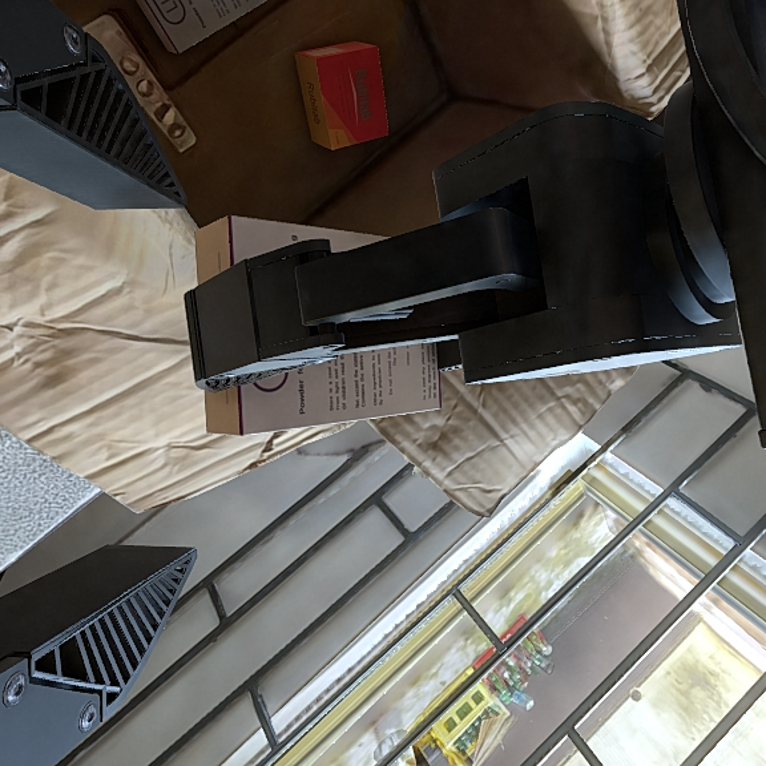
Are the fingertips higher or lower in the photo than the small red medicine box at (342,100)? Lower.
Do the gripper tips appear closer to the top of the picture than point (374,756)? Yes.
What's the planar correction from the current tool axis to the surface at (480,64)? Right 95 millimeters / up 250 millimeters.
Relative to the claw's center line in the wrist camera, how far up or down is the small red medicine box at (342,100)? Up 211 millimeters.
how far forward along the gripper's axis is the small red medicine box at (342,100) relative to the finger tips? 284 millimeters.
